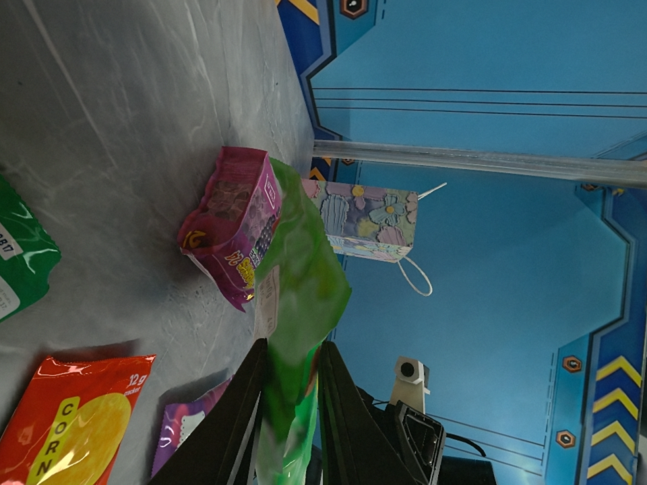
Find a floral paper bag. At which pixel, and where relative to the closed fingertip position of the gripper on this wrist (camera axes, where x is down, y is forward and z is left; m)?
(387, 213), offset (-0.101, 0.402, -0.128)

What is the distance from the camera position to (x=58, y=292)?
0.131m

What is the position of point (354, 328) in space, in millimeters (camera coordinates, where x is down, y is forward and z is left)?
(268, 806, -86)

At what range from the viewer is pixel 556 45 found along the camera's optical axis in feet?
1.412

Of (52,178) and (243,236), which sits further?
(243,236)

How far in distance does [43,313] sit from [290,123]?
1.588ft

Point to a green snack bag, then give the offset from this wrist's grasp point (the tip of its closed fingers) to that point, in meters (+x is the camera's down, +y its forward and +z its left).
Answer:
[288, 289], offset (-0.027, -0.009, 0.001)

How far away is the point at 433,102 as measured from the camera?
23.22 inches

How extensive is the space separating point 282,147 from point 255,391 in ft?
1.572

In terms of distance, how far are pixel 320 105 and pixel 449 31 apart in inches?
12.00

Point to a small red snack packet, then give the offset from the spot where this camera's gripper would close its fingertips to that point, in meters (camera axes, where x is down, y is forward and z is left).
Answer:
[46,436], offset (0.064, 0.026, 0.143)

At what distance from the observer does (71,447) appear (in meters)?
0.134

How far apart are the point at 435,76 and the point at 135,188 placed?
1.855 feet

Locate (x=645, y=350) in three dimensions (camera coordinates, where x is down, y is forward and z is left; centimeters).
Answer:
(27.5, 73.9, -80.8)

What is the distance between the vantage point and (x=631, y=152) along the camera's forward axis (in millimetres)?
713

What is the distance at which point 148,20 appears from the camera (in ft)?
0.535

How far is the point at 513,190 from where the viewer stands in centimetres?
80.0

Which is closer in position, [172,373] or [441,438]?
[172,373]

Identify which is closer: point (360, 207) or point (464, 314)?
point (360, 207)

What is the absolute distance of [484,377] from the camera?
2.509 feet
